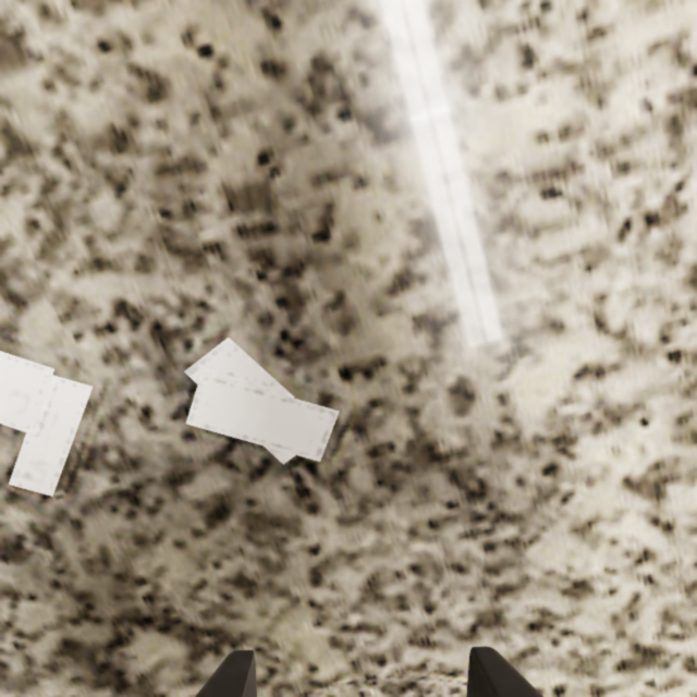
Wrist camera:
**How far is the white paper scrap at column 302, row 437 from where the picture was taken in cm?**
About 14.3 centimetres.

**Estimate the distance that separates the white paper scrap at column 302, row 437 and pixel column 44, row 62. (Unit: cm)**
7.6 centimetres

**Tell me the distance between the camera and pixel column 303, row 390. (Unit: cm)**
14.2 centimetres, roughly.

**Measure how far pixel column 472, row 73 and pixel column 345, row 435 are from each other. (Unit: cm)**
Around 6.7 centimetres, point to point.

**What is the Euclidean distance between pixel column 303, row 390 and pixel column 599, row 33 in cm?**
Just about 7.7 centimetres.

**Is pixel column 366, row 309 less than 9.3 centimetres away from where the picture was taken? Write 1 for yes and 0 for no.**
0

